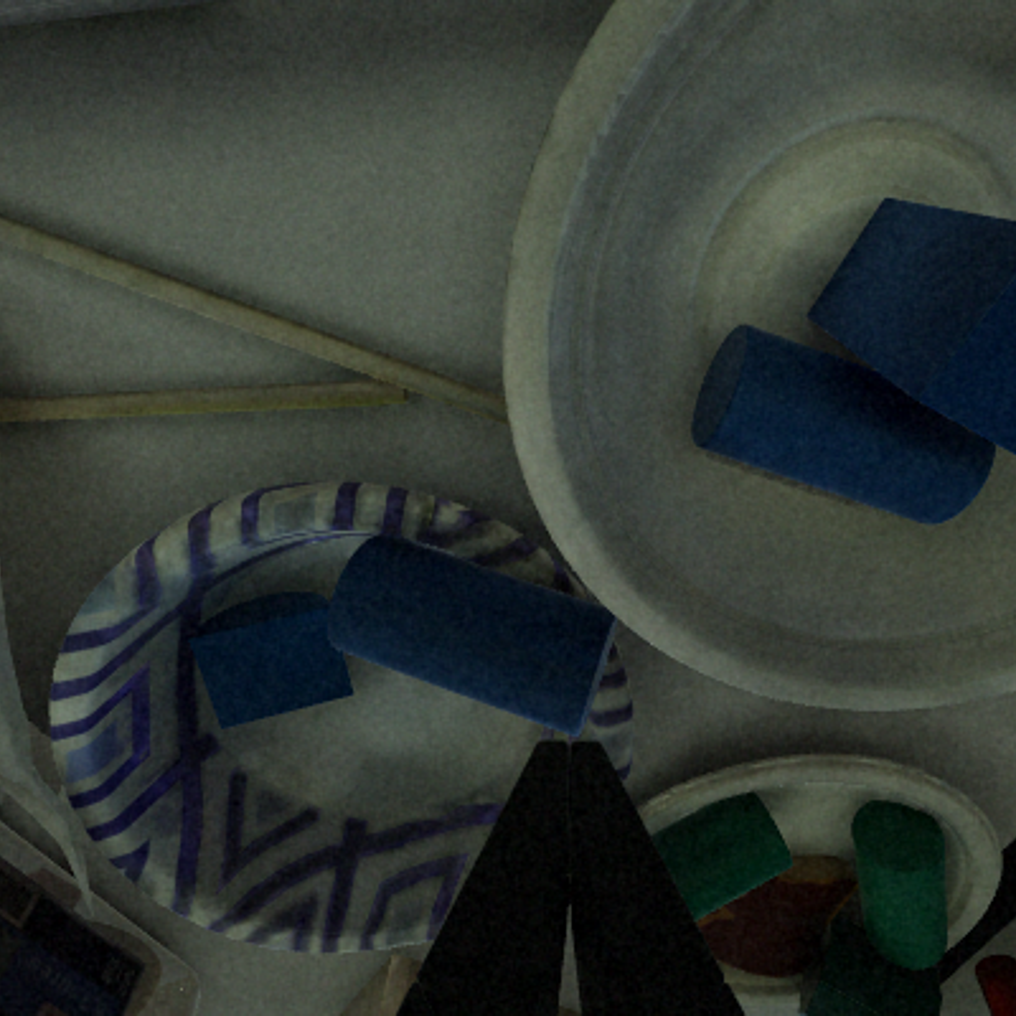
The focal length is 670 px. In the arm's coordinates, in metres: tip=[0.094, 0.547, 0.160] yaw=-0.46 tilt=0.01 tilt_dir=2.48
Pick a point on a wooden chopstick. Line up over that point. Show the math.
Wooden chopstick: pixel (278, 326)
Spot straight below the gripper: (568, 452)
Gap right in the image ≈ -0.070 m
Gap up in the image ≈ 0.036 m
Image right, in the arm's axes = (cos(yaw), sin(yaw)) = (cos(-0.46), sin(-0.46)) = (0.896, -0.444)
Image up, in the arm's axes = (-sin(yaw), cos(yaw)) = (0.444, 0.896)
Move = gap right · image right + gap up · image up = -0.070 · (0.896, -0.444) + 0.036 · (0.444, 0.896) = (-0.047, 0.063) m
Goal = tip + move = (0.094, 0.547) + (-0.047, 0.063) = (0.047, 0.610) m
Distance to move = √((-0.047)² + 0.063²) = 0.079 m
Lined up already (within 0.02 m)? 0.079 ≥ 0.02, so no
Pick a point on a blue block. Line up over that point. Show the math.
Blue block: pixel (895, 298)
Spot straight below the gripper: (568, 452)
Gap right in the image ≈ 0.061 m
Gap up in the image ≈ 0.049 m
Image right, in the arm's axes = (cos(yaw), sin(yaw)) = (cos(-0.46), sin(-0.46)) = (0.896, -0.444)
Image up, in the arm's axes = (-sin(yaw), cos(yaw)) = (0.444, 0.896)
Move = gap right · image right + gap up · image up = 0.061 · (0.896, -0.444) + 0.049 · (0.444, 0.896) = (0.076, 0.017) m
Goal = tip + move = (0.094, 0.547) + (0.076, 0.017) = (0.170, 0.564) m
Distance to move = √(0.076² + 0.017²) = 0.078 m
Lined up already (within 0.02 m)? 0.078 ≥ 0.02, so no
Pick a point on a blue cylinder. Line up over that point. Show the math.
Blue cylinder: pixel (905, 468)
Spot straight below the gripper: (568, 452)
Gap right in the image ≈ 0.073 m
Gap up in the image ≈ 0.013 m (as if seen from straight overhead; perspective puts the point's pixel below the landing spot)
Image right, in the arm's axes = (cos(yaw), sin(yaw)) = (cos(-0.46), sin(-0.46)) = (0.896, -0.444)
Image up, in the arm's axes = (-sin(yaw), cos(yaw)) = (0.444, 0.896)
Move = gap right · image right + gap up · image up = 0.073 · (0.896, -0.444) + 0.013 · (0.444, 0.896) = (0.071, -0.021) m
Goal = tip + move = (0.094, 0.547) + (0.071, -0.021) = (0.165, 0.526) m
Distance to move = √(0.071² + (-0.021)²) = 0.074 m
Lined up already (within 0.02 m)? 0.074 ≥ 0.02, so no
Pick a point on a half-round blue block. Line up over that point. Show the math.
Half-round blue block: pixel (270, 666)
Spot straight below the gripper: (568, 452)
Gap right in the image ≈ -0.081 m
Gap up in the image ≈ -0.052 m
Image right, in the arm's axes = (cos(yaw), sin(yaw)) = (cos(-0.46), sin(-0.46)) = (0.896, -0.444)
Image up, in the arm's axes = (-sin(yaw), cos(yaw)) = (0.444, 0.896)
Move = gap right · image right + gap up · image up = -0.081 · (0.896, -0.444) + (-0.052) · (0.444, 0.896) = (-0.096, -0.011) m
Goal = tip + move = (0.094, 0.547) + (-0.096, -0.011) = (-0.002, 0.536) m
Distance to move = √((-0.096)² + (-0.011)²) = 0.097 m
Lined up already (within 0.02 m)? 0.097 ≥ 0.02, so no
